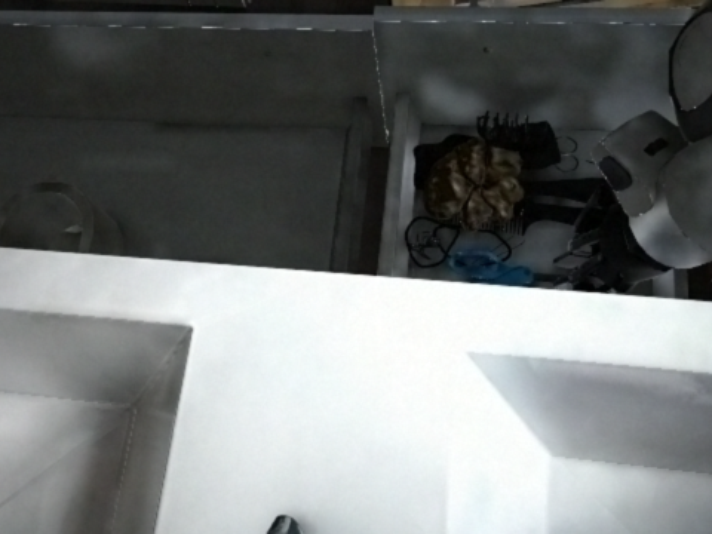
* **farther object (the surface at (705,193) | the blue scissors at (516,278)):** the blue scissors at (516,278)
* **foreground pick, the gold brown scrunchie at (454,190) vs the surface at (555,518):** the surface at (555,518)
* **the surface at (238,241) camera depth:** 821 mm
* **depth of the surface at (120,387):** 594 mm
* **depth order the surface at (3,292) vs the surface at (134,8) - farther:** the surface at (134,8)
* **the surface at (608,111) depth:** 772 mm
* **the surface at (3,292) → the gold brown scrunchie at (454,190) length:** 449 mm
